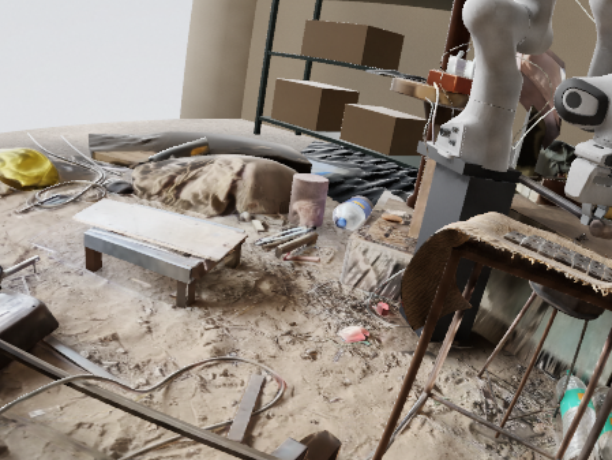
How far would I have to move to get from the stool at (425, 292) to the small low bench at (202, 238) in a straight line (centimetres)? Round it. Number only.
75
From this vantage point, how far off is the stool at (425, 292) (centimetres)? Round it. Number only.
68
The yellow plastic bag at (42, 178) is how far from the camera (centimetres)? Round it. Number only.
184
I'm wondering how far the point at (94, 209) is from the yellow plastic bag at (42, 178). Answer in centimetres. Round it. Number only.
65
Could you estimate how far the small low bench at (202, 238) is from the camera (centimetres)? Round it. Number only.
130
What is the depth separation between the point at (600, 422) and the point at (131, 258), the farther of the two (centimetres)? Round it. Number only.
70
